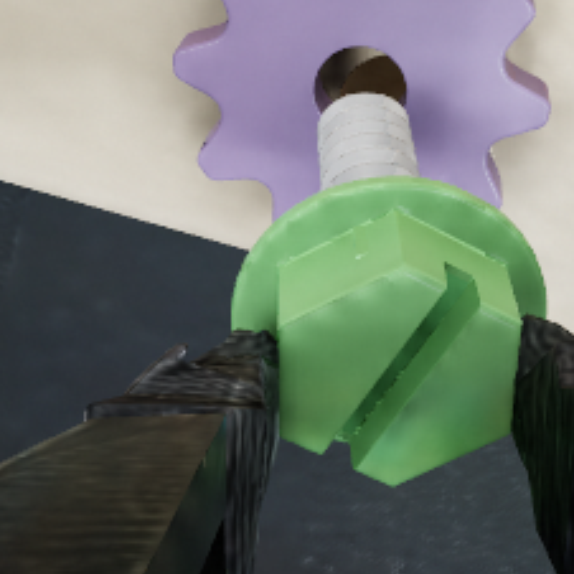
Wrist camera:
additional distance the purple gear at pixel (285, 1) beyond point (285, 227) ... 4.9 cm
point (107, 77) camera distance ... 20.8 cm
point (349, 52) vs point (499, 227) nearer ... point (499, 227)
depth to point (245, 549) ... 13.0 cm
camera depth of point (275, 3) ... 19.1 cm
